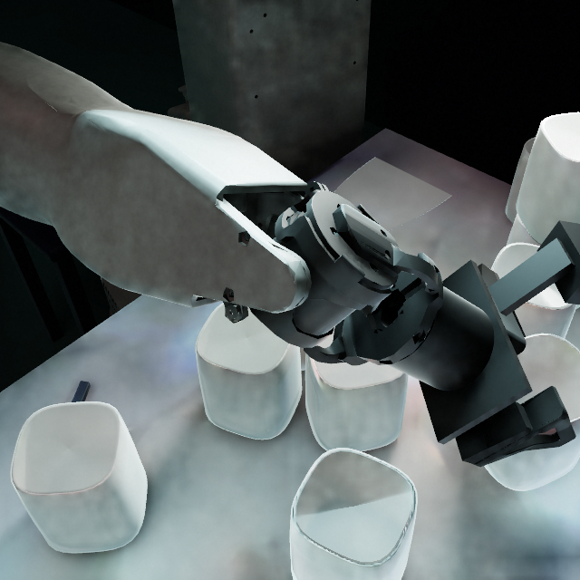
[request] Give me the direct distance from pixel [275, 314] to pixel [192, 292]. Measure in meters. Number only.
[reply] 0.045
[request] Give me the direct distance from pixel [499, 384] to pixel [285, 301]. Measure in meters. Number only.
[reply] 0.150
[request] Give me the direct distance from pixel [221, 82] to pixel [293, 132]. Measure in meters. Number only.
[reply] 0.109
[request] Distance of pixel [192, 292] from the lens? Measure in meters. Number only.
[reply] 0.345
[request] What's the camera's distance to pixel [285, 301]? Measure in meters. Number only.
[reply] 0.316
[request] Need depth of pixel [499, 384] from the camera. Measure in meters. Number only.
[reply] 0.386
